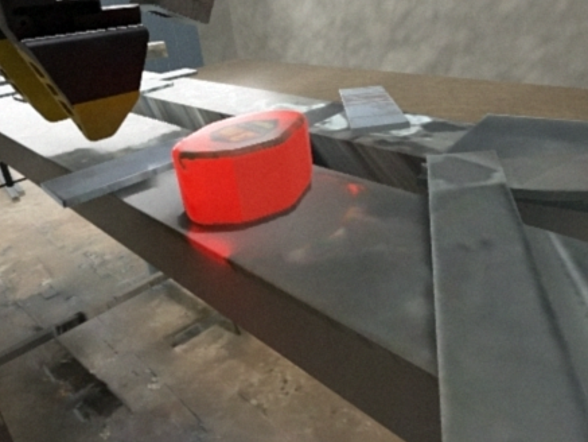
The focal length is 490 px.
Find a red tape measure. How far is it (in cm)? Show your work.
Location: (254, 159)
Endpoints: (178, 183), (310, 153)
Size in pixels = sqrt((310 - 178)**2 + (183 - 153)**2) = 135 px
True size ~ 6.9 cm
Distance = focal length * true size / size in pixels = 490 * 6.9 / 135 = 25.0 cm
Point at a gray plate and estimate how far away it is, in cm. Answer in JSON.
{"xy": [121, 175], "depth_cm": 30.0}
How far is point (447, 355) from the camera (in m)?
0.141
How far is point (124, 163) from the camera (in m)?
0.320
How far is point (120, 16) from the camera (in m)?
0.261
